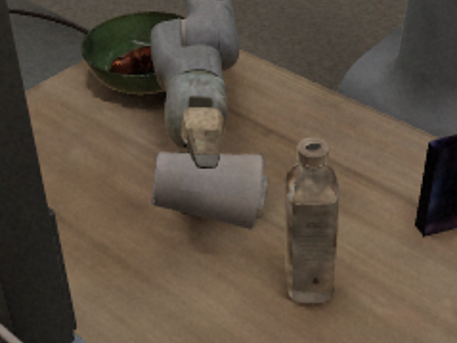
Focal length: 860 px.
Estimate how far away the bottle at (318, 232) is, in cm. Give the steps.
Actual size ≈ 5.8 cm
Endpoints: (285, 232), (338, 232)
Apparent size = 338 - 285 = 53 px
Depth = focal length · actual size / apparent size = 860 · 5.8 / 53 = 94.1 cm
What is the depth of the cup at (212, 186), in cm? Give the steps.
Actual size ≈ 12.4 cm
Endpoints: (155, 179), (261, 193)
Apparent size = √((261 - 155)² + (193 - 179)²) = 107 px
Depth = focal length · actual size / apparent size = 860 · 12.4 / 107 = 99.7 cm
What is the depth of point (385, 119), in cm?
129.3
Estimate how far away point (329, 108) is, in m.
1.324
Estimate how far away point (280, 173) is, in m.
1.210
